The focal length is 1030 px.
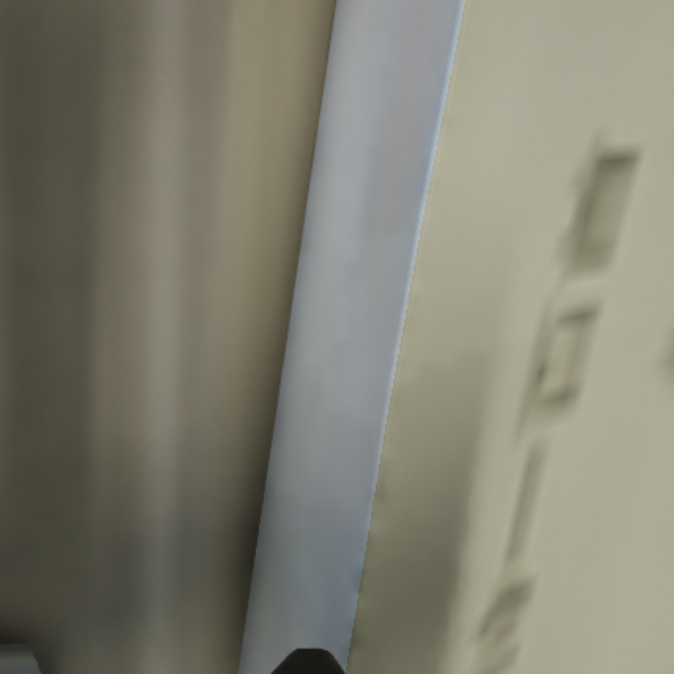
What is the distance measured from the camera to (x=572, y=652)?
0.633 ft

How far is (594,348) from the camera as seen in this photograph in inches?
6.44

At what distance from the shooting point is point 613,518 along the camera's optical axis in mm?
184

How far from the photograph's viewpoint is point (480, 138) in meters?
0.127

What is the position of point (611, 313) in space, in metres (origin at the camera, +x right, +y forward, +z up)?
(0.043, 0.163, 0.004)

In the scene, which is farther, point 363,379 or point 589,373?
point 589,373

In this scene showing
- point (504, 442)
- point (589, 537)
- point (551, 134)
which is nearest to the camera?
point (551, 134)

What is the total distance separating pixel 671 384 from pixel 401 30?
0.084 m

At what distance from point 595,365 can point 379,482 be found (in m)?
0.047

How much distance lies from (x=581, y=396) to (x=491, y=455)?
0.070 ft

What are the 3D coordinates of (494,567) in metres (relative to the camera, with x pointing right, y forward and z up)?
(0.025, 0.168, -0.037)

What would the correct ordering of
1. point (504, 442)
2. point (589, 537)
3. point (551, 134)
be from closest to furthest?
1. point (551, 134)
2. point (504, 442)
3. point (589, 537)

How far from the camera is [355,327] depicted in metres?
0.141

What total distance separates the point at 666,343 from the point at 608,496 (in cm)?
2.9

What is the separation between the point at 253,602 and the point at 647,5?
0.111 meters

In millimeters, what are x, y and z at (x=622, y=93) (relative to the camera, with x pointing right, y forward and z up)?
(40, 144, 34)

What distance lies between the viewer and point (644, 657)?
20.4 centimetres

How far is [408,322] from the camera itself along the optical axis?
0.131m

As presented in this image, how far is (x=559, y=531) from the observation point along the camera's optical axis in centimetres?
17.7

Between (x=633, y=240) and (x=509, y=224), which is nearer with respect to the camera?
(x=509, y=224)

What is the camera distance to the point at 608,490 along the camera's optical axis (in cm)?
18.0

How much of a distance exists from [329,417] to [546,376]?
0.116ft

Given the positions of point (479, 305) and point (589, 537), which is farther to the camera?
point (589, 537)
